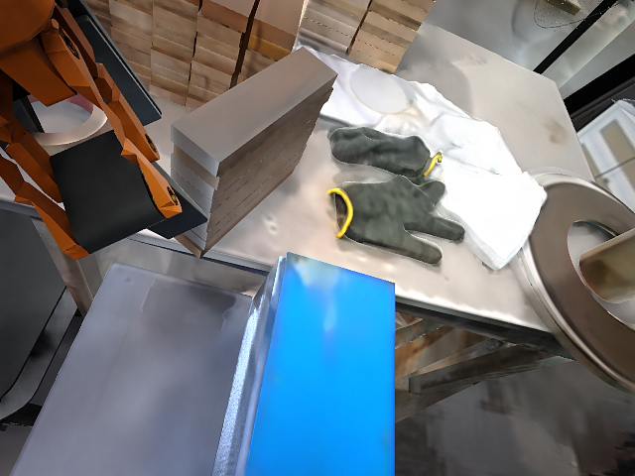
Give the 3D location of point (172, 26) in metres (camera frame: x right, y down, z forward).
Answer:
(-0.155, -0.226, 0.398)

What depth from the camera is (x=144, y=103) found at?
7.19 inches

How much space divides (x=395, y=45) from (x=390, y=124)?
0.519ft

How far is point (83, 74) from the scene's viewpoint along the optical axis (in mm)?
80

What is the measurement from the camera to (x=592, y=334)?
51.5 cm

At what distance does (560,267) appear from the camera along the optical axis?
1.839 feet

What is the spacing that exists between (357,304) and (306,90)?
197mm

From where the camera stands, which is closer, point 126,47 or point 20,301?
point 126,47

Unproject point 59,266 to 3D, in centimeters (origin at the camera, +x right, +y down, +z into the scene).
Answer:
(-41.9, 4.6, 60.6)

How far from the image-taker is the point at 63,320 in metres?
0.86

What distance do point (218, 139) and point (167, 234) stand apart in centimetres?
12.7

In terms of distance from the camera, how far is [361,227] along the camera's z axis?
485 millimetres

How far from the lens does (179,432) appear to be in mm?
295

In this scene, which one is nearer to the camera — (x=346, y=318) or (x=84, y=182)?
(x=84, y=182)

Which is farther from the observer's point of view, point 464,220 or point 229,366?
point 464,220

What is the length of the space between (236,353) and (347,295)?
0.12 metres

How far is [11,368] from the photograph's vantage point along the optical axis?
673mm
